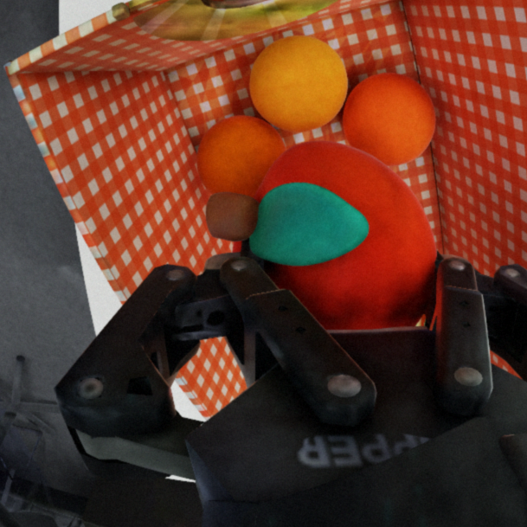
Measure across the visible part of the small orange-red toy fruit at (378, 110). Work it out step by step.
Actual size ≈ 4.4 cm
Endpoints: (349, 95), (431, 139)
Size in the image = √((431 - 349)² + (139 - 95)²) = 93 px
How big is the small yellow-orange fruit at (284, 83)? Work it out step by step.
Actual size ≈ 4.4 cm
Endpoints: (249, 83), (347, 83)
Size in the image = 347 - 249 = 98 px
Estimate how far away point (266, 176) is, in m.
0.153
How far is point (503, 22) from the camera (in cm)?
12.8
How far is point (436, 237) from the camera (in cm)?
25.5
